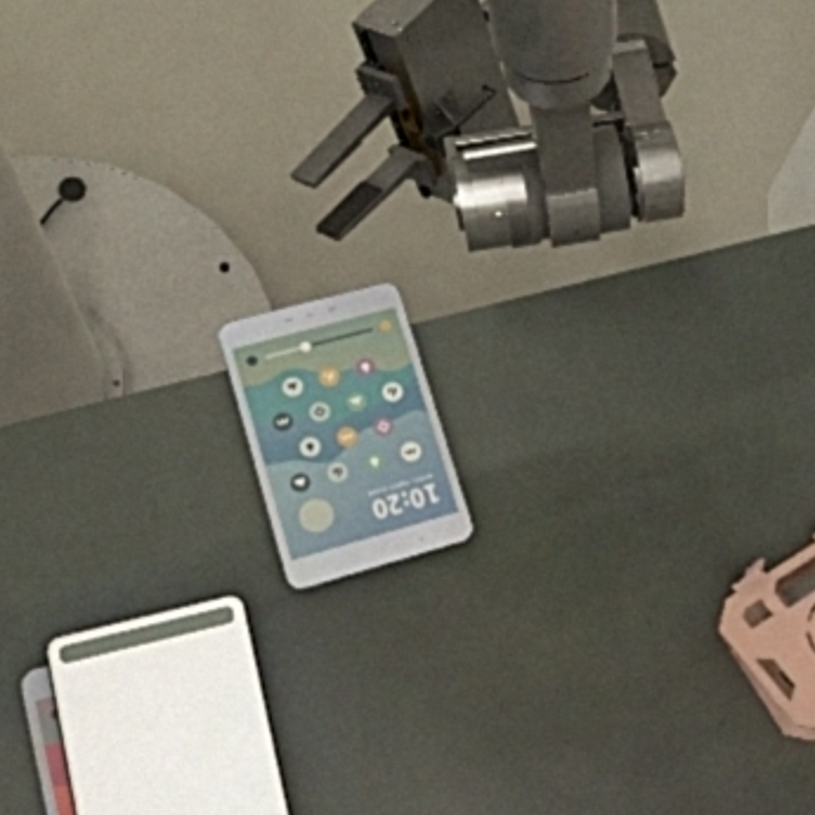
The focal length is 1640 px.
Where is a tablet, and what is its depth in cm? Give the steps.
Location: (313, 424)
Opposite edges: (304, 302), (383, 566)
Size in pixels = √((383 - 304)² + (566 - 302)²) = 276 px
Physical size ≈ 20.2 cm
Depth = focal length × physical size / size in pixels = 1640 × 20.2 / 276 = 120.0 cm
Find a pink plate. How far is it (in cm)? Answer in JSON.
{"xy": [768, 639], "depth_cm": 112.9}
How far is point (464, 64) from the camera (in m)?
1.203
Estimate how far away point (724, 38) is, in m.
2.183
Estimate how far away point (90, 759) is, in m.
1.065
